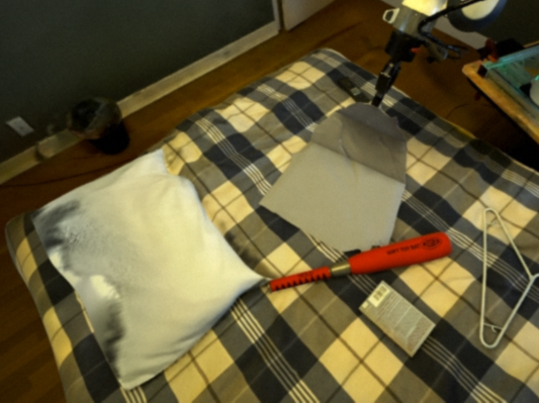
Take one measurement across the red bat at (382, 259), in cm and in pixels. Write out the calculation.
True span ≈ 52.8 cm
Opposite edges: (268, 288), (450, 242)
Apparent span = sqrt((450 - 268)^2 + (288 - 242)^2) = 188 px
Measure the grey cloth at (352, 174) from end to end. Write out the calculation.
True span ≈ 41.2 cm
Opposite edges: (315, 237), (388, 116)
Apparent span = sqrt((388 - 315)^2 + (237 - 116)^2) = 141 px
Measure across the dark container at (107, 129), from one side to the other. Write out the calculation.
True span ≈ 27.4 cm
Opposite edges: (90, 142), (114, 102)
Apparent span = sqrt((114 - 90)^2 + (142 - 102)^2) = 47 px
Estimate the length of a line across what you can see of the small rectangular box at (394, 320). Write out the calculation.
True span ≈ 10.6 cm
Opposite edges: (384, 333), (410, 303)
Apparent span = sqrt((410 - 384)^2 + (333 - 303)^2) = 40 px
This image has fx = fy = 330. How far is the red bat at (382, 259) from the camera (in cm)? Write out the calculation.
Distance = focal length * true span / apparent span = 330 * 52.8 / 188 = 92.7 cm
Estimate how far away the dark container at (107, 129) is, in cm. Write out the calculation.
Distance = focal length * true span / apparent span = 330 * 27.4 / 47 = 192.4 cm
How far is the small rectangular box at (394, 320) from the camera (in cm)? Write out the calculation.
Distance = focal length * true span / apparent span = 330 * 10.6 / 40 = 87.5 cm
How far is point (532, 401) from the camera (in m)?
0.769
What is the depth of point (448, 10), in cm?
56.7
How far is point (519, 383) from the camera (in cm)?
77.9
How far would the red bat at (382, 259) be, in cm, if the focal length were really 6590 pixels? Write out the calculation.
Distance = focal length * true span / apparent span = 6590 * 52.8 / 188 = 1850.8 cm
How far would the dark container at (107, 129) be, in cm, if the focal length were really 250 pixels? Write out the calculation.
Distance = focal length * true span / apparent span = 250 * 27.4 / 47 = 145.7 cm
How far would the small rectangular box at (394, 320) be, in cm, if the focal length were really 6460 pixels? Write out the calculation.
Distance = focal length * true span / apparent span = 6460 * 10.6 / 40 = 1711.9 cm
